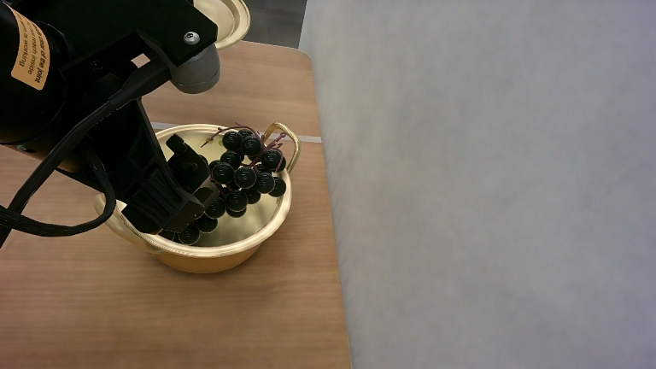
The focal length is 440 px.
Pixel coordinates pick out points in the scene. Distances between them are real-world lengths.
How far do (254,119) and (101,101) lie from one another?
0.387m

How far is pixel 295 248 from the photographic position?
0.486 meters

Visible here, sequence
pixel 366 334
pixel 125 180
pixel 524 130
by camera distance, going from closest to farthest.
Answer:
pixel 524 130
pixel 125 180
pixel 366 334

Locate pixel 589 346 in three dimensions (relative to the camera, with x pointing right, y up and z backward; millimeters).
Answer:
(97, -60, -163)

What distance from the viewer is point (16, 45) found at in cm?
17.7

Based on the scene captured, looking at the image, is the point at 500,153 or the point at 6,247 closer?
the point at 500,153

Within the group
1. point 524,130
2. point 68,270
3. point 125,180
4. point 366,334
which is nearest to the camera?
point 524,130

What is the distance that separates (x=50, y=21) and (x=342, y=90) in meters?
0.343

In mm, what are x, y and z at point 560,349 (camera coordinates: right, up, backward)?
(93, -66, -176)

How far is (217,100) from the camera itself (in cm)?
61.3

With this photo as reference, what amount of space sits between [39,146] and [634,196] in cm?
25.0

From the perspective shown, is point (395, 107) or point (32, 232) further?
point (395, 107)

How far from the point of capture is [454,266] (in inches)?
10.05

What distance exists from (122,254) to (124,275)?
0.023 m

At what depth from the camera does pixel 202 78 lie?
214mm

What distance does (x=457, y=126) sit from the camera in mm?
263

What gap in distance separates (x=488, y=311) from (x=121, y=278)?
34.0cm

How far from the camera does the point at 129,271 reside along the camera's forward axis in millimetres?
424

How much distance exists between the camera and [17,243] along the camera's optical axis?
41.6 cm

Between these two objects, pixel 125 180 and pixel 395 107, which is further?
pixel 395 107

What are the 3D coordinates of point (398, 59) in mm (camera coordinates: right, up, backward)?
(58, 103, -361)

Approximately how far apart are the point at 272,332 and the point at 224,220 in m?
0.136

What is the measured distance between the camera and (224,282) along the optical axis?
17.33 inches
